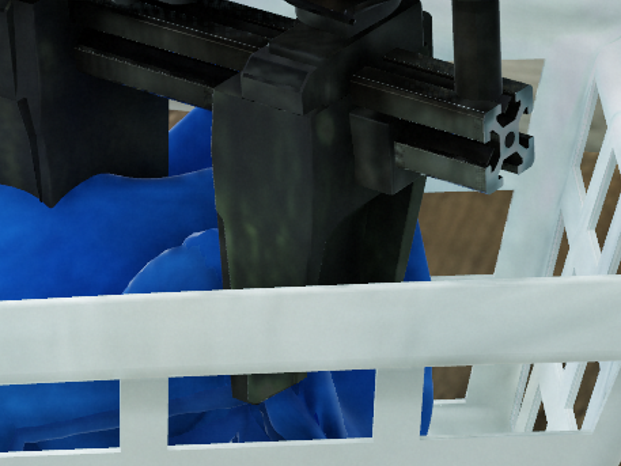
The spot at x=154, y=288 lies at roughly 532 mm from the camera.
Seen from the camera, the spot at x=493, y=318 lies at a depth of 503 mm.
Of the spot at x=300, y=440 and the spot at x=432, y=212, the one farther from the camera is the spot at x=432, y=212.
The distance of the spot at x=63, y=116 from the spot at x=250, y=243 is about 36 mm.
